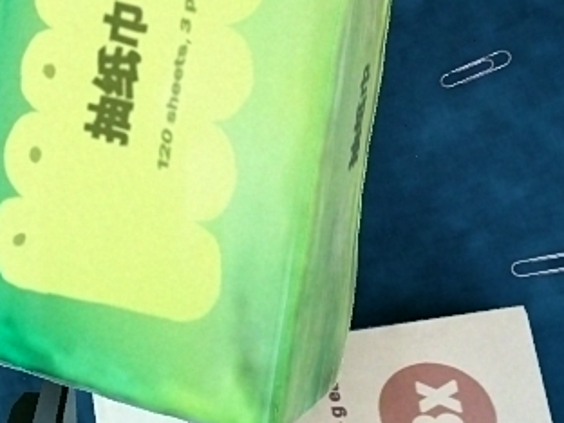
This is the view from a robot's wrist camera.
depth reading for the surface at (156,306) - 10 centimetres.
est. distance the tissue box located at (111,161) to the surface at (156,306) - 3 centimetres.
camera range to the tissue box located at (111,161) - 11 centimetres.
